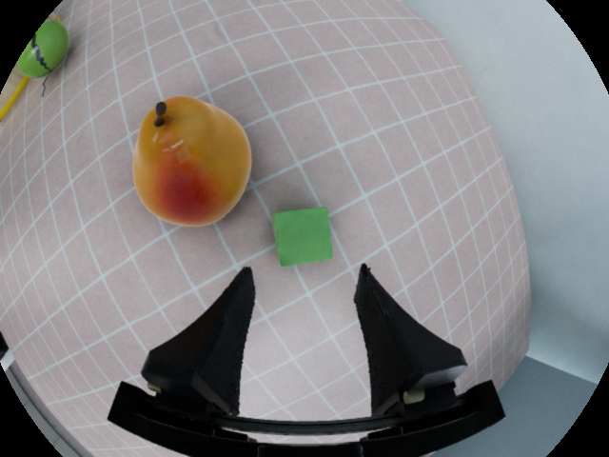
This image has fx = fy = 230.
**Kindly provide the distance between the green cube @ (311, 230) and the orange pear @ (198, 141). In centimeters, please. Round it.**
8 centimeters.

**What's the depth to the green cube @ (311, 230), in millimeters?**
142 millimeters.

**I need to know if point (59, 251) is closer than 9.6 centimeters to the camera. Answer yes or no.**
No.

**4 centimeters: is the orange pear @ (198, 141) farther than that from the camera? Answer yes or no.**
Yes.

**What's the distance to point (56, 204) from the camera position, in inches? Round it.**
5 inches.

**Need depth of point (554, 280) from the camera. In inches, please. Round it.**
8 inches.

